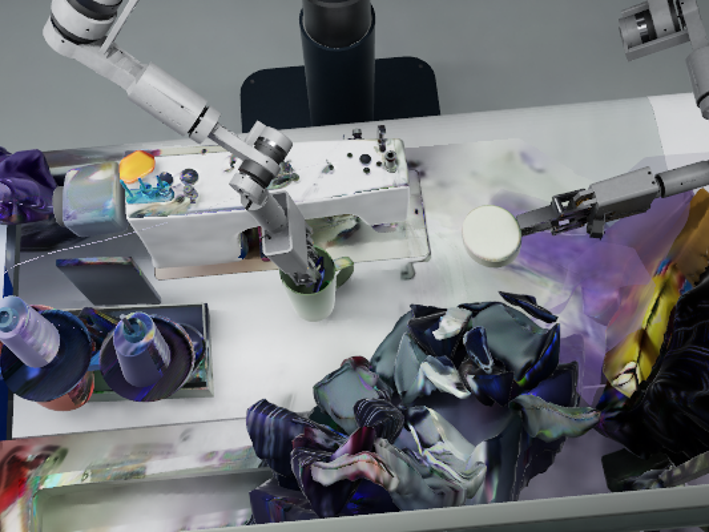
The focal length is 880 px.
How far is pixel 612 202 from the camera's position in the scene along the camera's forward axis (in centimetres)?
135.3

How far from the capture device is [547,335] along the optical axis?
52.67 inches

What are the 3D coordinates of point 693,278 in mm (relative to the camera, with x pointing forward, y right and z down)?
(1529, 583, 22)

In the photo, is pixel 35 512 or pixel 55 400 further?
pixel 35 512

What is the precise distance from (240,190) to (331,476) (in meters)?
0.389

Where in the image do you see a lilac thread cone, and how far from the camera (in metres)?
(37,335), 1.170 metres

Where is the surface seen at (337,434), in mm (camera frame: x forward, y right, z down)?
(1322, -26, 253)

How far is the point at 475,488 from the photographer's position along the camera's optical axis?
1.231 metres

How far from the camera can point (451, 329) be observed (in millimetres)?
1292

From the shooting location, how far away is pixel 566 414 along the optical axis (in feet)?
4.264

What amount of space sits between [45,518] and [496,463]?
33.76 inches

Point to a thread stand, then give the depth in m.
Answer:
(29, 387), 1.245 m

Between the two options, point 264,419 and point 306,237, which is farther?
point 306,237

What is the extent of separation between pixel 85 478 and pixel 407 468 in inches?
26.76

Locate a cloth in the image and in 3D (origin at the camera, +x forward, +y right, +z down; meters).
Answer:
[635,359], at (1.415, 0.447, 0.149)

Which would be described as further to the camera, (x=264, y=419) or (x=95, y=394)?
(x=95, y=394)

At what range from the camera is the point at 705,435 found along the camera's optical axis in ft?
4.479

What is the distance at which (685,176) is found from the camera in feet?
4.529

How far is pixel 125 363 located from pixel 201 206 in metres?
0.343

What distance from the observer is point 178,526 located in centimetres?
158.8
